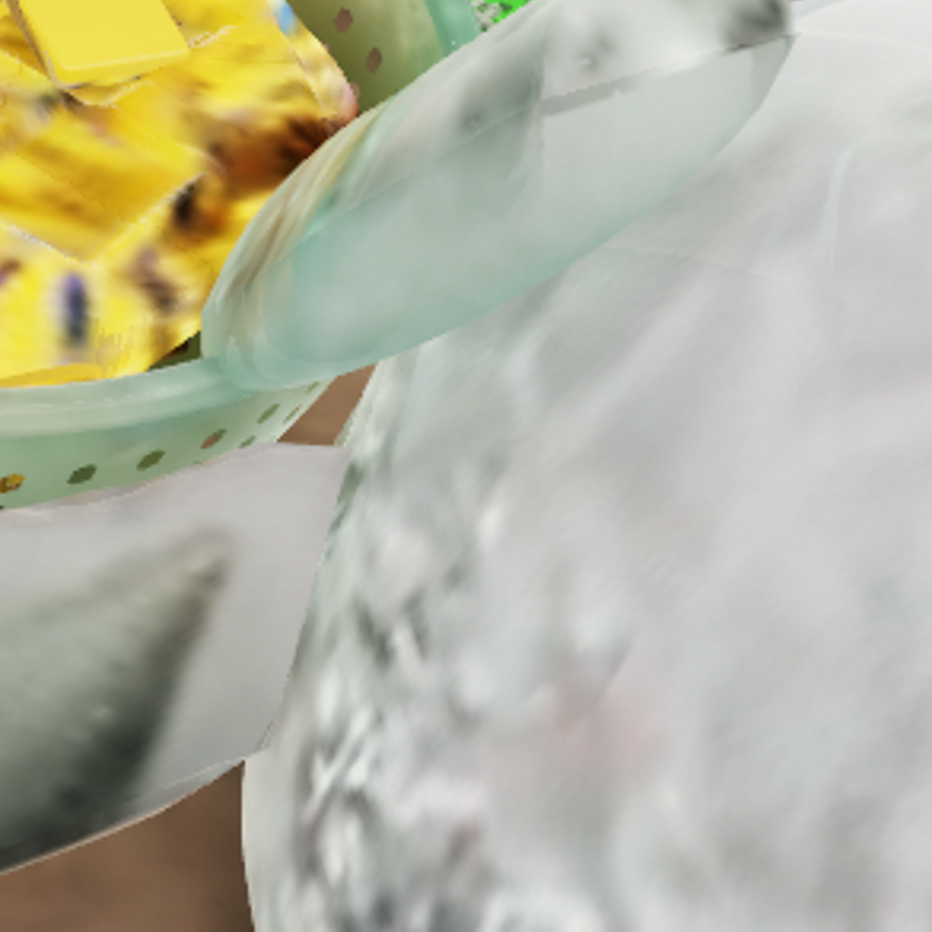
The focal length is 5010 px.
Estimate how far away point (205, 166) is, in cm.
102.4
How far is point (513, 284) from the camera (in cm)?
91.0
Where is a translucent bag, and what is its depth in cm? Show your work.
Location: (313, 271)
Edges: (429, 69), (562, 269)
Span in pixels = √((562 − 429)² + (269 − 69)²) = 240 px
Physical span ≈ 4.4 cm
Depth = focal length × physical span / span in pixels = 5010 × 4.4 / 240 = 91.8 cm
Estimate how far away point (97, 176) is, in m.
1.021
